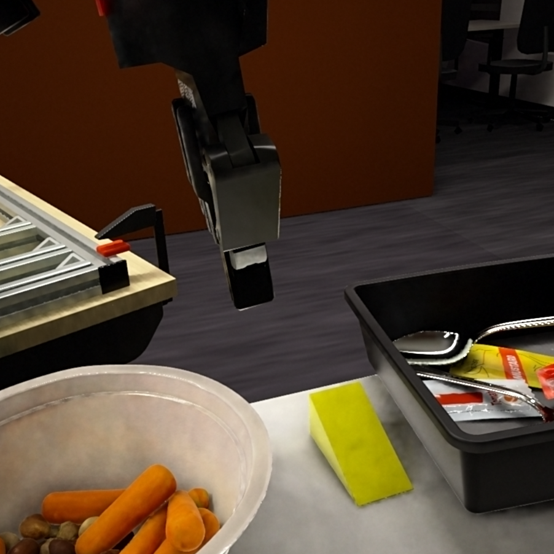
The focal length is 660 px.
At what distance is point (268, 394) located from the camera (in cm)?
192.2

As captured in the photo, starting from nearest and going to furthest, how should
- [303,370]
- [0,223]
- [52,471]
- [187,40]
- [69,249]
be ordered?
[187,40]
[52,471]
[69,249]
[0,223]
[303,370]

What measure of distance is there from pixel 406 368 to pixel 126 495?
142 mm

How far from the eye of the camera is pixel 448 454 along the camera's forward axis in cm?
29.9

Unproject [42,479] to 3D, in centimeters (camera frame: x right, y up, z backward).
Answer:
(-11.1, -9.6, -31.5)

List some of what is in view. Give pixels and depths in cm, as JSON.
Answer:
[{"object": "metal spoon", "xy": [459, 346], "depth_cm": 41.3}, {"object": "yellow block", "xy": [378, 473], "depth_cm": 32.0}, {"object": "metal utensil", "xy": [436, 374], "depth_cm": 39.2}, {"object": "baby carrot", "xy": [153, 488], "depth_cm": 29.1}]

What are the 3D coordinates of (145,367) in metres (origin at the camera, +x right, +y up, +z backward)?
(-0.065, -0.045, -0.326)

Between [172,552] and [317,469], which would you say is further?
[317,469]

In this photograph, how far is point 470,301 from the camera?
0.432 metres

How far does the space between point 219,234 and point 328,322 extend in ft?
6.663

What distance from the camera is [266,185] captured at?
0.877 feet

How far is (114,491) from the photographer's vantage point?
30.3cm

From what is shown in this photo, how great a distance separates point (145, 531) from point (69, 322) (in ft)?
1.773

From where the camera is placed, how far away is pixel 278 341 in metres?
2.203

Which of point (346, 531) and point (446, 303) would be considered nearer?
point (346, 531)

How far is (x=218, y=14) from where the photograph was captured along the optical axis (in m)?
0.261

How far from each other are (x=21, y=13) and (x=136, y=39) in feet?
0.147

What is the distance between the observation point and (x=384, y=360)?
0.371m
